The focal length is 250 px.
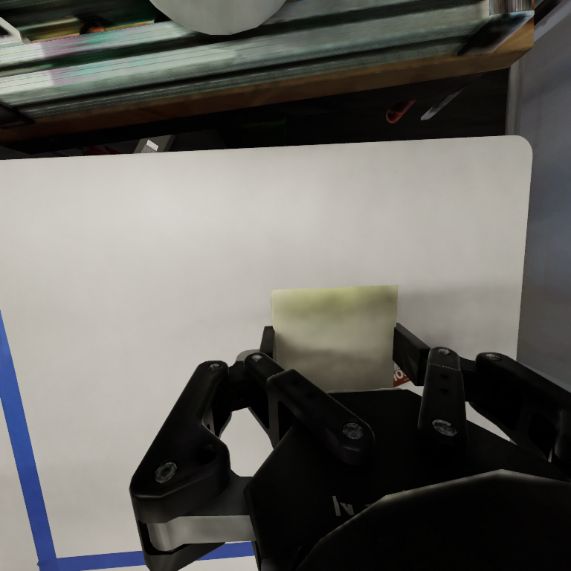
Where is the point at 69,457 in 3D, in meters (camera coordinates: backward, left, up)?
(-0.306, 0.269, -0.215)

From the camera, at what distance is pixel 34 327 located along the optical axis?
11.08 inches

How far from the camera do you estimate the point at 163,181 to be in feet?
0.865

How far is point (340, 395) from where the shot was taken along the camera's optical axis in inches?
3.63

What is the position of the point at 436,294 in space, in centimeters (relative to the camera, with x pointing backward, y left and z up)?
(-29.3, -18.0, -1.1)

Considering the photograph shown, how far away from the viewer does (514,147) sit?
27.2 cm

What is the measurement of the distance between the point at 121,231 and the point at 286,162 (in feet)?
0.643

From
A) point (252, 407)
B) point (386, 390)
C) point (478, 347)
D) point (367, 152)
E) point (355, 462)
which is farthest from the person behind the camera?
point (478, 347)

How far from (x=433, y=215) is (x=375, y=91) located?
0.563ft

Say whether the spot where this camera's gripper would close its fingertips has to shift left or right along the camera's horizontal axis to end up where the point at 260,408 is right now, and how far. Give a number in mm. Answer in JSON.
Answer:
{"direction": "left", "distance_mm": 41}

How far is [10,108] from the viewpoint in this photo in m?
0.226

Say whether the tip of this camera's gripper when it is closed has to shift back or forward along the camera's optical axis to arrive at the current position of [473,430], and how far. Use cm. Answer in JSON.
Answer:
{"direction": "back", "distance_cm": 9.5}

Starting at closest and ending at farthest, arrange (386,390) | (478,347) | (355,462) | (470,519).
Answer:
1. (470,519)
2. (355,462)
3. (386,390)
4. (478,347)

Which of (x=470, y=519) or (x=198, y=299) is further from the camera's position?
(x=198, y=299)

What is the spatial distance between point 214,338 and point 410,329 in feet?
0.773

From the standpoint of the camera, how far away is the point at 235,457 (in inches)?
12.37

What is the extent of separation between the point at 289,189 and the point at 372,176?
0.303 feet

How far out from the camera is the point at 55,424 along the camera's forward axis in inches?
11.77

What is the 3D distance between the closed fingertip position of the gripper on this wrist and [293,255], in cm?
13.0

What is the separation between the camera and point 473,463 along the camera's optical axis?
2.53 inches

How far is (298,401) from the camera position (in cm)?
8.0

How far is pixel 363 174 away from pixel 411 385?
0.261m

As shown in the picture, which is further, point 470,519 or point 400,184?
point 400,184

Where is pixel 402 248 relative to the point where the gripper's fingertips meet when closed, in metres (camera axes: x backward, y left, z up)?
(-0.114, -0.105, 0.075)

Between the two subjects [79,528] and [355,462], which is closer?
[355,462]

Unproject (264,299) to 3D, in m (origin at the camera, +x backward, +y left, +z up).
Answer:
(-0.286, 0.025, -0.017)

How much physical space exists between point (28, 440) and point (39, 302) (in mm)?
176
